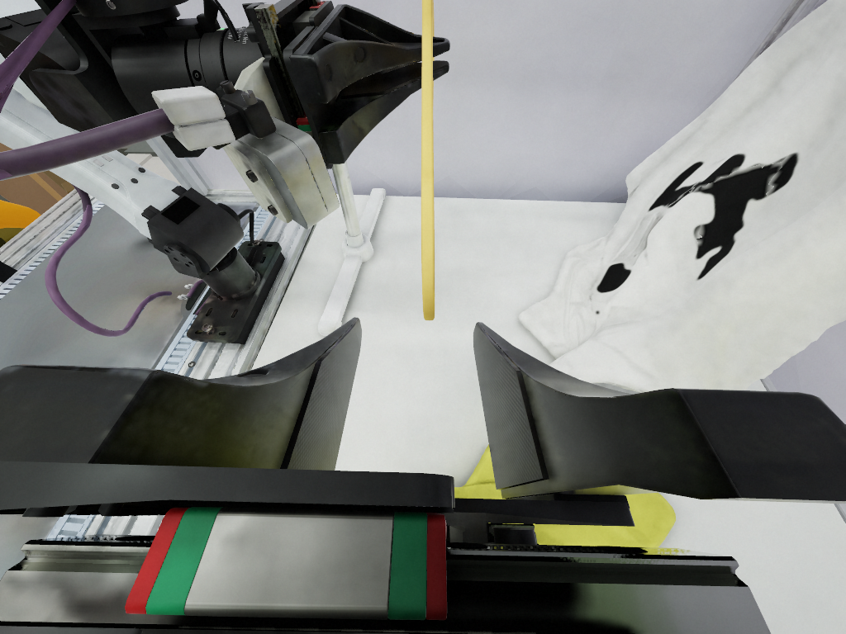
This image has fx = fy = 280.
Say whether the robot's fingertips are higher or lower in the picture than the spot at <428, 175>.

lower

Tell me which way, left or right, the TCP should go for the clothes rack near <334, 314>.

left

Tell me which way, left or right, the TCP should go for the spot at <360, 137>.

left

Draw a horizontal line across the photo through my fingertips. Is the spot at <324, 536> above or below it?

below

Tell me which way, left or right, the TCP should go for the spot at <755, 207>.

right

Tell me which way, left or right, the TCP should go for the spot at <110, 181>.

left

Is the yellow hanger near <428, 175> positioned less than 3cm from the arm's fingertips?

no

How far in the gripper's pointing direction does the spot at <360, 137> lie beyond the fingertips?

0.130m

